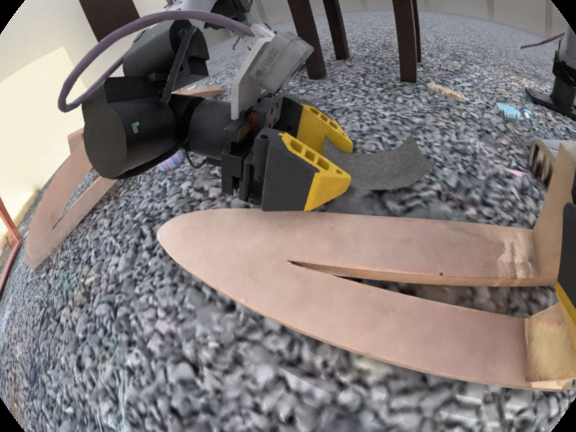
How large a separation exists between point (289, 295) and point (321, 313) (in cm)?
2.8

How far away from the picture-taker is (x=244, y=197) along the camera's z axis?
0.620 feet

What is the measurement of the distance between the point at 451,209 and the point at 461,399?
0.549ft

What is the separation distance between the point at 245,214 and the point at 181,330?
0.127 metres

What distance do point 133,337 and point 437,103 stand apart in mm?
544

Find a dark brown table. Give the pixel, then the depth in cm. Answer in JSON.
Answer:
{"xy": [406, 61], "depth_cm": 35.2}

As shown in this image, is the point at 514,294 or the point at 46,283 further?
the point at 46,283

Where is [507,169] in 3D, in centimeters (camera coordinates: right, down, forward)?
(26.5, -5.6, 19.1)

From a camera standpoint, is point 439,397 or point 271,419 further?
point 271,419

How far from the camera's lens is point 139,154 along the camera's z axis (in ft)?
0.463

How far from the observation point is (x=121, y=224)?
0.326 meters

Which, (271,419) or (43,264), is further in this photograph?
(43,264)

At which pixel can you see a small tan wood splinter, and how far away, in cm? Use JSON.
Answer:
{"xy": [459, 95], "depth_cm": 29.7}

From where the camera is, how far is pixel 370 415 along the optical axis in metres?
0.105

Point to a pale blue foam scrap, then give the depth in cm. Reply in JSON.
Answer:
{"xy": [510, 114], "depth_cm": 24.2}

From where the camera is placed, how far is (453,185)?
0.206 m

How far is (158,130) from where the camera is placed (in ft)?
0.498

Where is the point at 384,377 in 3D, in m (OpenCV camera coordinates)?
(0.063, 0.106, 0.119)

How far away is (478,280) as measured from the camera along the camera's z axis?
0.422ft

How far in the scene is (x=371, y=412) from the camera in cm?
10.7
